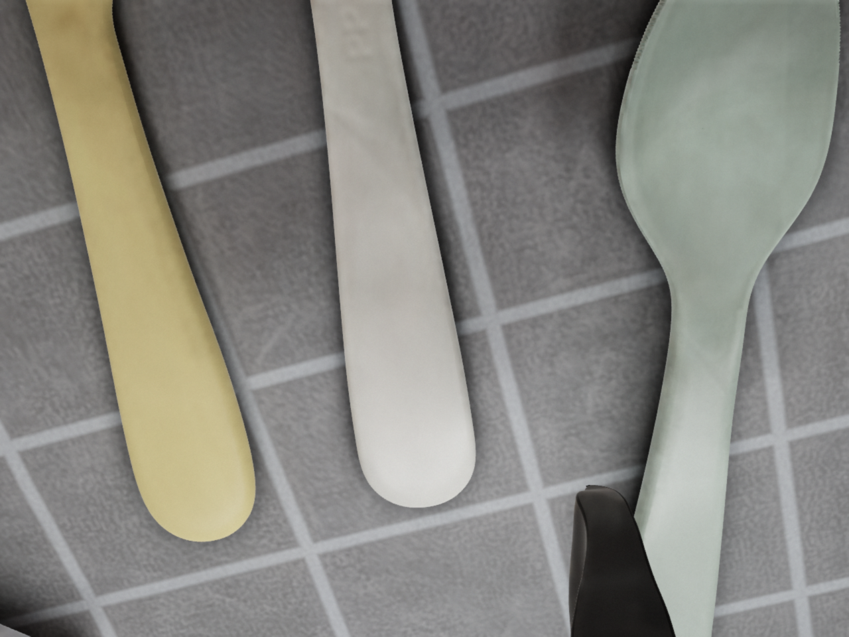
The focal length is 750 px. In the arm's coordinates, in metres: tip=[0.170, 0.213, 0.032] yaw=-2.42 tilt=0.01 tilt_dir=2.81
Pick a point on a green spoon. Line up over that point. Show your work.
Green spoon: pixel (698, 135)
Spot straight below the gripper: (704, 473)
Error right in the image ≈ -0.005 m
Error up in the image ≈ 0.058 m
Image right, in the arm's axes = (cos(yaw), sin(yaw)) = (cos(-2.42), sin(-2.42)) = (-0.751, -0.661)
Image up, in the arm's axes = (-sin(yaw), cos(yaw)) = (0.661, -0.751)
Move = error right × image right + error up × image up = -0.005 × (-0.751, -0.661) + 0.058 × (0.661, -0.751) = (0.042, -0.040) m
New position = tip + move = (0.170, 0.213) + (0.042, -0.040) = (0.212, 0.173) m
Distance to move = √(0.042² + (-0.040)²) = 0.058 m
Lined up before moving (within 0.02 m)? 0.058 ≥ 0.02, so no
